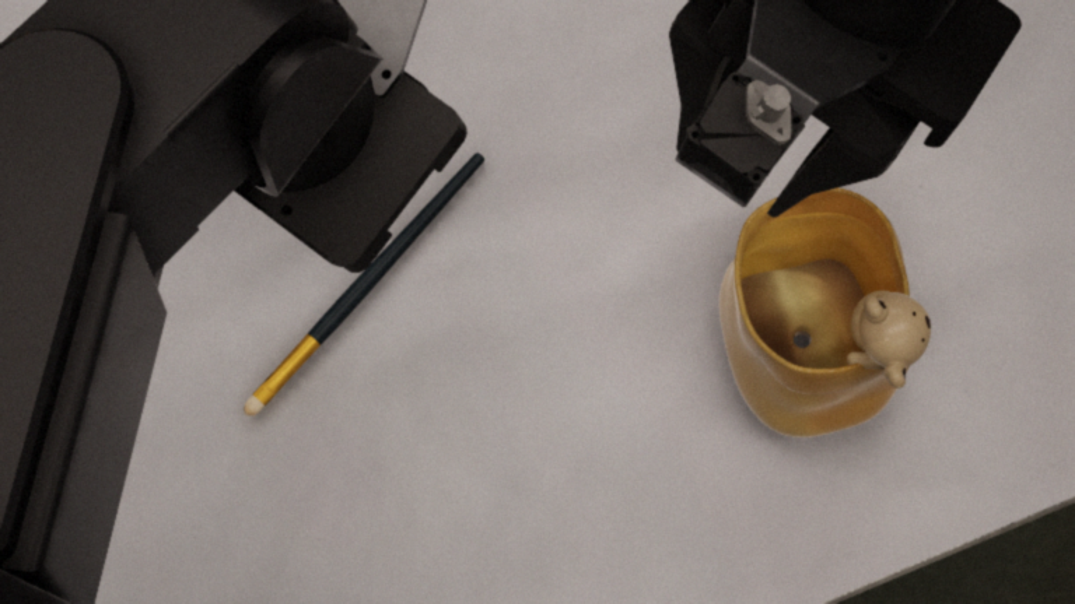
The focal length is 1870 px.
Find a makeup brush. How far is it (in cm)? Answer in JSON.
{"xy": [261, 394], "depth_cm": 77.6}
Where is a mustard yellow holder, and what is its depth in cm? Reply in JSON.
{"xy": [848, 242], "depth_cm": 76.8}
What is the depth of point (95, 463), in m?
0.50
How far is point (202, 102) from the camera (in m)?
0.52
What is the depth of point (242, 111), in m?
0.54
